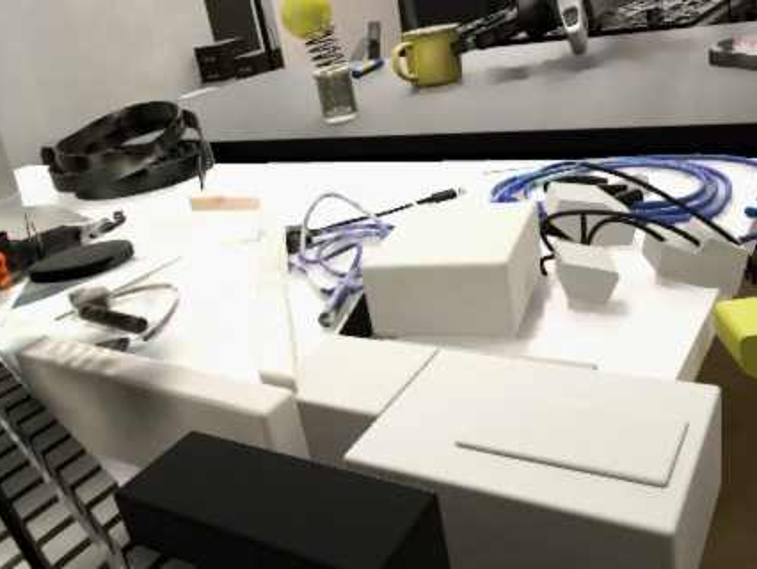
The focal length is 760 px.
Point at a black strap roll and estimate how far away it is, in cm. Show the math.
Location: (98, 169)
Edge pixels: (55, 157), (209, 143)
Size in the image = √((209 − 55)² + (157 − 143)²) = 155 px
Real size ≈ 20.2 cm
Depth = focal length × real size ÷ size in the image = 760 × 20.2 ÷ 155 = 99.0 cm
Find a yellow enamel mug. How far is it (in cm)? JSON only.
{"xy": [439, 63], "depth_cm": 120.6}
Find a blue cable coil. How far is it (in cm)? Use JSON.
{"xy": [702, 175], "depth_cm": 66.2}
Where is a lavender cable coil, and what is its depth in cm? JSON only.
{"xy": [340, 297], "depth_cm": 53.9}
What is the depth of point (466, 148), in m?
0.90
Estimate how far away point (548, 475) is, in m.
0.27
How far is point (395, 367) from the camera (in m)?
0.36
